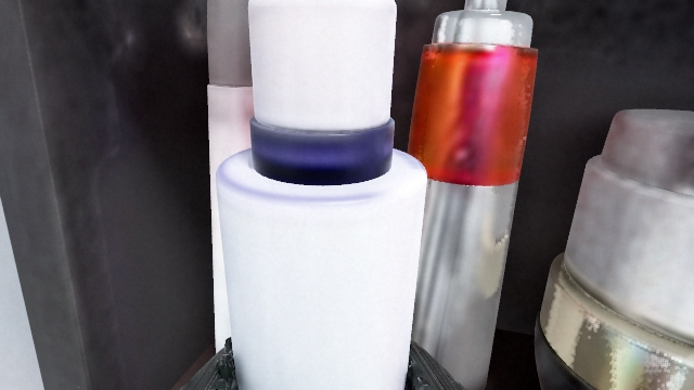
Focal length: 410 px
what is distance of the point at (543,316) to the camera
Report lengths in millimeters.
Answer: I'd estimate 132mm.
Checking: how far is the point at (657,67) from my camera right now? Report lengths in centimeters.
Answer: Around 14.4cm.
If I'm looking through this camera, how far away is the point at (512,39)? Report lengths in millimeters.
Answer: Estimated at 109mm.
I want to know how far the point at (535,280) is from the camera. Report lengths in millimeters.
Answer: 177mm from the camera.
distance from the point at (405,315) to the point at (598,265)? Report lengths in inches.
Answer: roughly 2.8in
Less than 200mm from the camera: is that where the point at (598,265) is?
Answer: Yes
